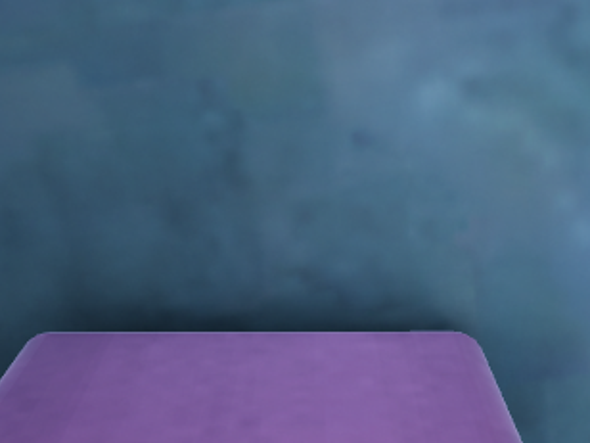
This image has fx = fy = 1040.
Let me know the depth of point x=121, y=185. [inches] Leave out the unit. 5.8
How far is point x=108, y=93 located from point x=401, y=392 (inches)? Leave out the unit. 2.2
is point x=401, y=392 nearer to camera compared to point x=154, y=298
Reply YES or NO. YES.
From the camera, how far is point x=192, y=231 (inches)? Leave out the unit. 5.8
Roughly how far is point x=154, y=298 from point x=121, y=185 in the actual scene (inches)? Leave out the unit. 0.7
Point x=504, y=200 and point x=192, y=231: distance (inches)? Leave out the unit. 1.7
Estimate depth: point x=585, y=142. [inches] Leave out the unit. 5.7
